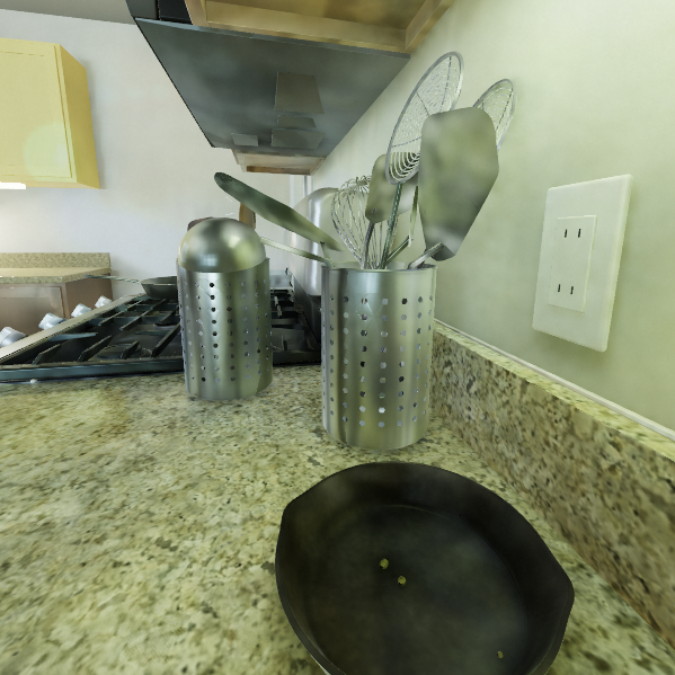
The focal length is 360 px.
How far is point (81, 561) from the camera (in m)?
0.24
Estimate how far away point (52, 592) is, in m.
0.21
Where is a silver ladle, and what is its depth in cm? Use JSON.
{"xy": [238, 248], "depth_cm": 31.4}
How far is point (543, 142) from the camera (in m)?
0.30
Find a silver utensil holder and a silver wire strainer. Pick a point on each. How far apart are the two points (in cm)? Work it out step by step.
Silver utensil holder: at (221, 388), depth: about 46.2 cm
Silver wire strainer: at (461, 77), depth: about 25.9 cm
Gap across the image: about 35.7 cm
Depth gap = 46.2 - 25.9 = 20.3 cm
Straight-line distance = sqrt(gap across the image^2 + depth gap^2) = sqrt(35.7^2 + 20.3^2) = 41.1 cm
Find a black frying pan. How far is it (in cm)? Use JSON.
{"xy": [469, 603], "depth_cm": 20.6}
